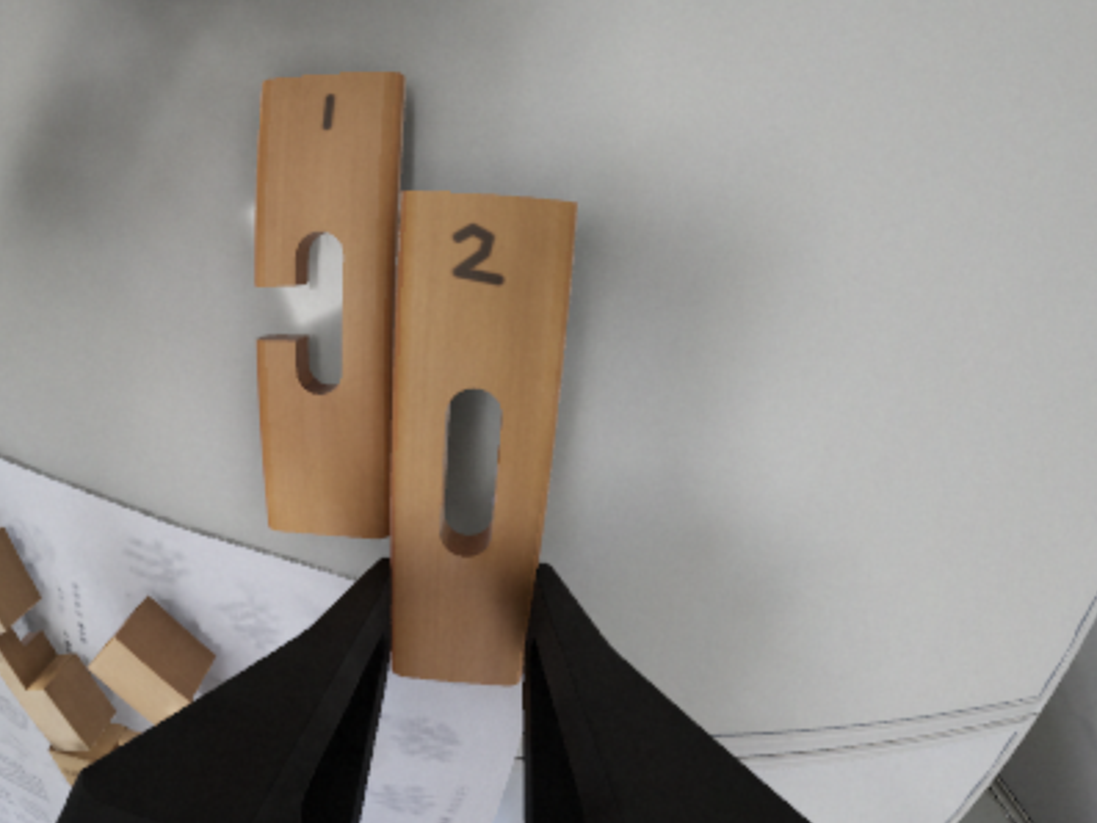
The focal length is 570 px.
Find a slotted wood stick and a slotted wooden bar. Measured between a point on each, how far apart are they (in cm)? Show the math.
Slotted wood stick: pixel (330, 142), depth ≈ 9.1 cm
Slotted wooden bar: pixel (457, 586), depth ≈ 10.4 cm
Offset across the image ≈ 8.4 cm
Depth offset = 10.4 − 9.1 = 1.3 cm
Distance = √(offset across the image² + depth offset²) = √(8.4² + 1.3²) = 8.5 cm
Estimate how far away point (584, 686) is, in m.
0.064
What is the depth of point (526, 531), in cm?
9.9
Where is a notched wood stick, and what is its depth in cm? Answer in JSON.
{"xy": [147, 675], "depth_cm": 11.8}
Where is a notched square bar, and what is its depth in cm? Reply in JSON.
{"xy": [42, 672], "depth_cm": 13.4}
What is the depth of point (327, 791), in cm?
8.5
